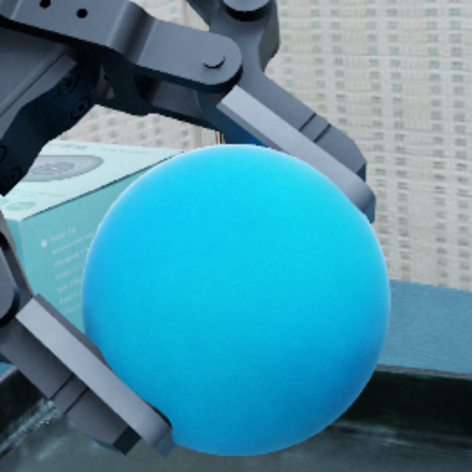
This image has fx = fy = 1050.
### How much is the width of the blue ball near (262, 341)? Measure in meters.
0.055

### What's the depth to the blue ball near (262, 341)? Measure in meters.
0.187

